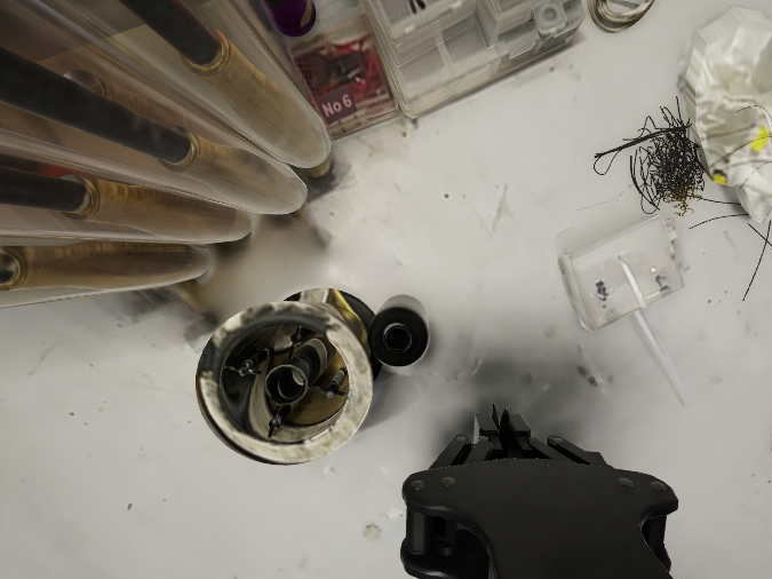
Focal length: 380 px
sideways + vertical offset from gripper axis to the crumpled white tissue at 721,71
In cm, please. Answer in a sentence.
You'd move 12.5 centimeters right and 18.6 centimeters up.
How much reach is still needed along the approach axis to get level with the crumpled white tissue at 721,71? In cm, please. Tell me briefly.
Estimated 2.8 centimeters.
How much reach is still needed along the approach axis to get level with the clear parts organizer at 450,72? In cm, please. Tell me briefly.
Estimated 2.2 centimeters.
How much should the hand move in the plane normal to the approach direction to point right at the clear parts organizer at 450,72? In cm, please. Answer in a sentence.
Go 2.2 centimeters left and 18.0 centimeters up.
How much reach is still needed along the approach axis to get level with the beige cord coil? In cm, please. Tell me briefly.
Estimated 4.1 centimeters.
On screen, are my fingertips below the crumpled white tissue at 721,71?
Yes.
